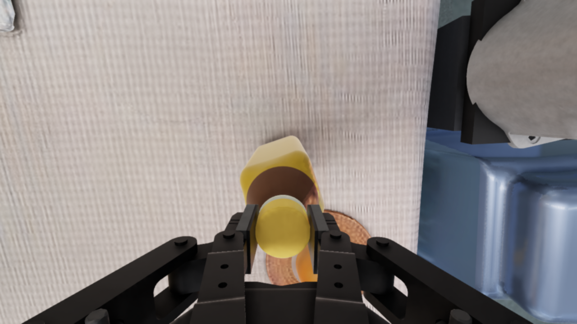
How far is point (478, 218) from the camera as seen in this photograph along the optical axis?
0.448m

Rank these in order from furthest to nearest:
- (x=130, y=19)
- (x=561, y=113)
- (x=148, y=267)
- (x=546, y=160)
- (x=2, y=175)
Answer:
(x=546, y=160), (x=2, y=175), (x=130, y=19), (x=561, y=113), (x=148, y=267)

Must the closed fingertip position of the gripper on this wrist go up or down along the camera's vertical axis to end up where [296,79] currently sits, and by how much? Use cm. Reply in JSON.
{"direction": "up", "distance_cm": 14.1}

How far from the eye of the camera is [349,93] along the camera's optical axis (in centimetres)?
34.0

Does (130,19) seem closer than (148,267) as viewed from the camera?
No

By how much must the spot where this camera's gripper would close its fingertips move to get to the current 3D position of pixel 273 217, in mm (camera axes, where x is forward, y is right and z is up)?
(-14, -5, 7)

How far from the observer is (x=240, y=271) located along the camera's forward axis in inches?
3.16

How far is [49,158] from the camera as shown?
14.16 inches

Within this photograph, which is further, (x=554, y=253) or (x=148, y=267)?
(x=554, y=253)

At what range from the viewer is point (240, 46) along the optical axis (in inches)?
12.97

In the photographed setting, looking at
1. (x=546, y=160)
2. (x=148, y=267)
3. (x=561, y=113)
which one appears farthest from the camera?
(x=546, y=160)

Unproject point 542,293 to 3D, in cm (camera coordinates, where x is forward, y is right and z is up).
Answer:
(38.4, 36.7, -19.0)

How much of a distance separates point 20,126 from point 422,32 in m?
0.531

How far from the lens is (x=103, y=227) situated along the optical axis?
0.380 metres

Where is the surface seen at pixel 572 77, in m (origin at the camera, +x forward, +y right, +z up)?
(0.217, 0.232, 0.070)

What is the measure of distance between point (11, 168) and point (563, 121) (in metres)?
0.651

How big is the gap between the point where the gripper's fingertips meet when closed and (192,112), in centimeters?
25.0

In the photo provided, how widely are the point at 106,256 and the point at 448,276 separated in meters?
0.451

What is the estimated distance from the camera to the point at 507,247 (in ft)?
1.407

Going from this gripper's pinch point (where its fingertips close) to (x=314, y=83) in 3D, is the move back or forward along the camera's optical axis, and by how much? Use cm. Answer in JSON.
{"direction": "forward", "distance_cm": 18.6}

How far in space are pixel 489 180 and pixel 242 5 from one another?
0.446 meters

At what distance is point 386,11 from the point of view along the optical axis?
321 millimetres

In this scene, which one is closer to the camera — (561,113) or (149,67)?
(561,113)

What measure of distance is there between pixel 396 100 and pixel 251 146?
19.8 centimetres

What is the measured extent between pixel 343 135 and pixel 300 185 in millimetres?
194

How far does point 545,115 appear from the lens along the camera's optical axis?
0.860ft

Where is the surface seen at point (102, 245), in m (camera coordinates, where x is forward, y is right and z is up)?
(0.385, -0.270, -0.121)
